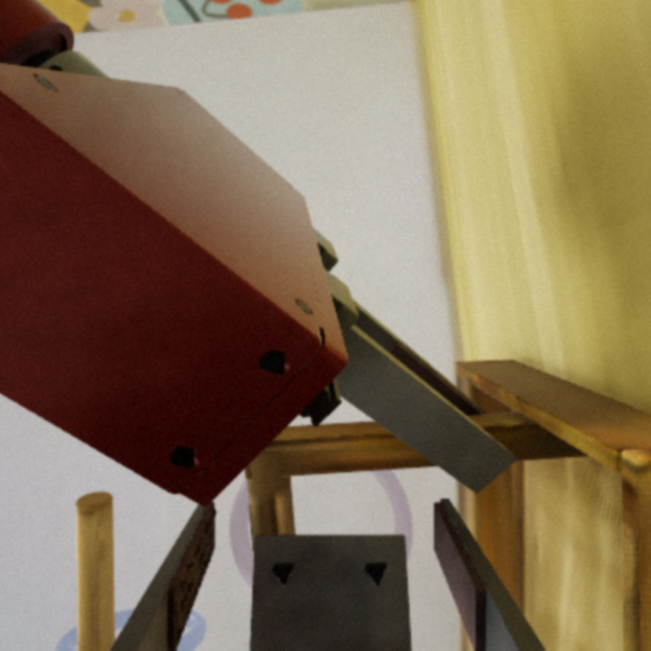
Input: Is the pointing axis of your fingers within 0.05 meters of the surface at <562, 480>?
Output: No
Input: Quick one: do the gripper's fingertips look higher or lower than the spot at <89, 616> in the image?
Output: Higher
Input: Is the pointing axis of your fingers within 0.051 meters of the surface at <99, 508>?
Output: No
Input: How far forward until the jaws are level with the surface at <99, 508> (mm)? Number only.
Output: 48
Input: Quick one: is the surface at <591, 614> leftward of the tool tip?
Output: No
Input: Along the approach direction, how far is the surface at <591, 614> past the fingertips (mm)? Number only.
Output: 12
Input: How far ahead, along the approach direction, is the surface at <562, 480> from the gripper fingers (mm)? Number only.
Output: 33
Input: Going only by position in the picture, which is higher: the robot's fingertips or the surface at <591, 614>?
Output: The robot's fingertips
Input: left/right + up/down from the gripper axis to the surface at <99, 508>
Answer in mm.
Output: left: 112; down: 17
